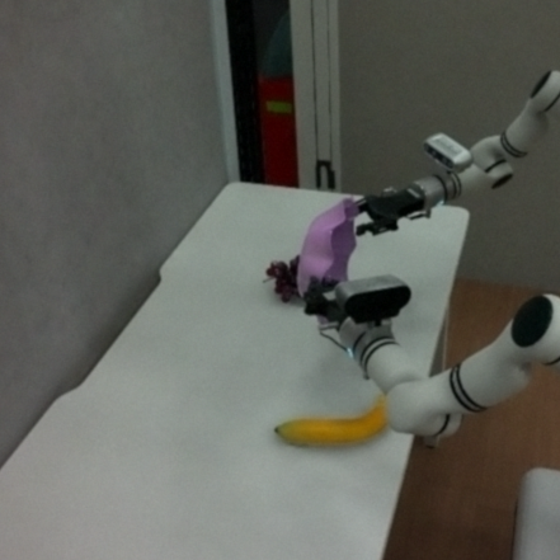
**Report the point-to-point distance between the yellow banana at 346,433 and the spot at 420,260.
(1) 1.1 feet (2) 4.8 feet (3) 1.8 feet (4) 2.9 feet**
3

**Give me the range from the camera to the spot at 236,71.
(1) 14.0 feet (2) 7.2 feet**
2

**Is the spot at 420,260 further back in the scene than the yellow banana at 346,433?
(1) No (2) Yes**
2

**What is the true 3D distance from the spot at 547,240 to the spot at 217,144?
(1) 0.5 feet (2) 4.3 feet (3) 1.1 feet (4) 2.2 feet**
2

